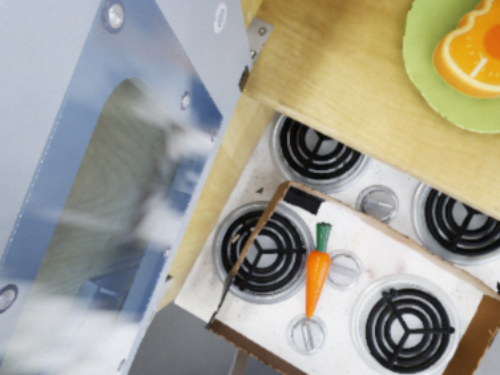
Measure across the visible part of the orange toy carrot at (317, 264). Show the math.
Real size: about 12.7 cm
Edge pixels: (309, 318), (325, 222)
Size in the image = sqrt((325 - 309)^2 + (318 - 222)^2) = 97 px
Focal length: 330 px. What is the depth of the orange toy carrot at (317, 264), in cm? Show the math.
Distance = focal length * real size / size in the image = 330 * 12.7 / 97 = 43.2 cm
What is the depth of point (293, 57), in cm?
21.0
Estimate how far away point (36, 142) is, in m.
0.069
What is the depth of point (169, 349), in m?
1.090
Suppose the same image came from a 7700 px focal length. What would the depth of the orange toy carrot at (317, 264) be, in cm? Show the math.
Distance = focal length * real size / size in the image = 7700 * 12.7 / 97 = 1008.1 cm
